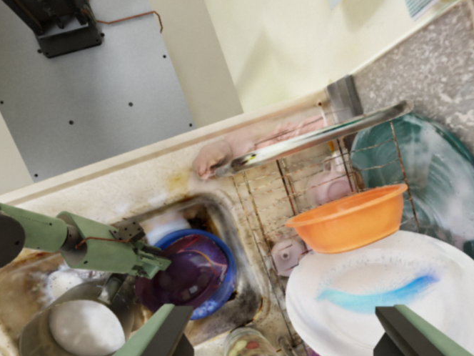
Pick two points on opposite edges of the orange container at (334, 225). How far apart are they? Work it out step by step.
True size ≈ 12.8 cm
Edge pixels: (302, 239), (403, 205)
Size in pixels = √((403 − 302)² + (239 − 205)²) = 107 px
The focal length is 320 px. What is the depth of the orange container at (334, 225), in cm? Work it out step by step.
Depth = focal length × true size / size in pixels = 320 × 12.8 / 107 = 38.3 cm
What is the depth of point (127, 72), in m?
1.016
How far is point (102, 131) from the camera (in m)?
1.015
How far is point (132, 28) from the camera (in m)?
1.008
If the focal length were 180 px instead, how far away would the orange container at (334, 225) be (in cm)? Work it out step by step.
Depth = focal length × true size / size in pixels = 180 × 12.8 / 107 = 21.5 cm
